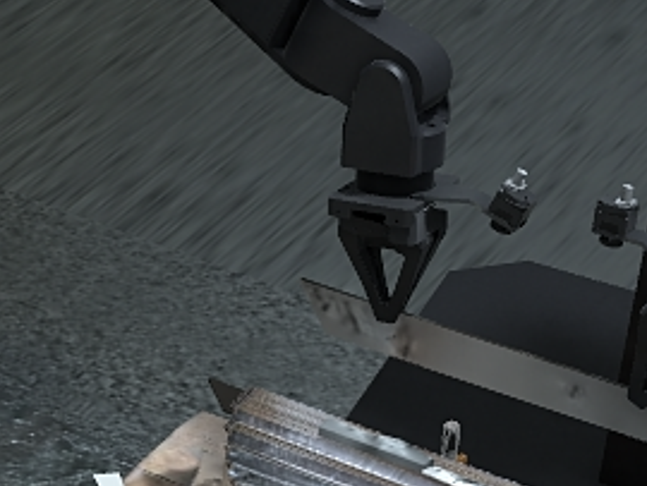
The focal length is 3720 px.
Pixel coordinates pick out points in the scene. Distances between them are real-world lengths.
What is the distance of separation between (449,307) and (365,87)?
0.879 m

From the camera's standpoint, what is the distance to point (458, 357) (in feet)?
8.824

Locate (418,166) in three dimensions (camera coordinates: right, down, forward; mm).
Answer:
(67, -54, 2634)

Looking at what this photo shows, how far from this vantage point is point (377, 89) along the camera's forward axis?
262.2 centimetres

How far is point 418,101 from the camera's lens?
8.604ft

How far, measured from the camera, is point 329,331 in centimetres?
272.6

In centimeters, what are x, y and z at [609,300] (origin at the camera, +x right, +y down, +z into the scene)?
(27.2, 5.5, 353.3)

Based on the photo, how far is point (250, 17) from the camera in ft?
8.802

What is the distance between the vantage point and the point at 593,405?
2.657 meters

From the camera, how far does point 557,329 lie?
3474 millimetres

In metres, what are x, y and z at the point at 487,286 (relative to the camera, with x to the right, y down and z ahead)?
(0.156, 0.041, 3.527)

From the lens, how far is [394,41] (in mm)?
2629

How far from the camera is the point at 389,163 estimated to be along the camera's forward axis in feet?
8.639
